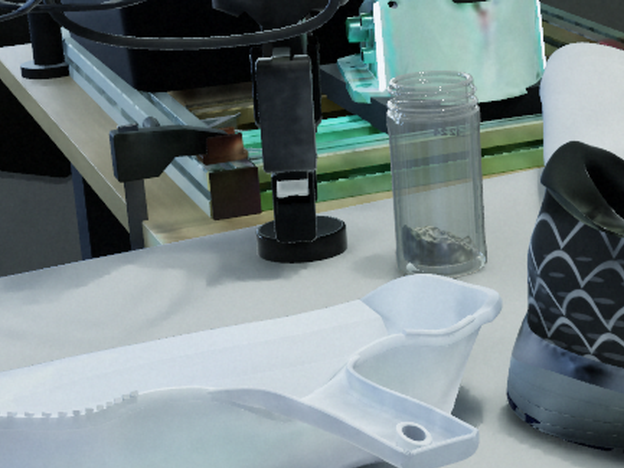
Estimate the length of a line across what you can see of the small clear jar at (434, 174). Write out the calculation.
Actual span: about 4.6 cm
Edges: (392, 176), (481, 172)
Span in the image = sqrt((481 - 392)^2 + (176 - 172)^2) = 89 px
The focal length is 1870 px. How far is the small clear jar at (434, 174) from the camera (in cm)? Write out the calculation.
Depth = focal length * actual span / span in the image = 1870 * 4.6 / 89 = 96.7 cm
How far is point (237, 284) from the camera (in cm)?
97.5
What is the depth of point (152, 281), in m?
0.99
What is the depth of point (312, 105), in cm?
94.0
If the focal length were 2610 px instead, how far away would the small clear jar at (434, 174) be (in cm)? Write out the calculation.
Depth = focal length * actual span / span in the image = 2610 * 4.6 / 89 = 134.9 cm
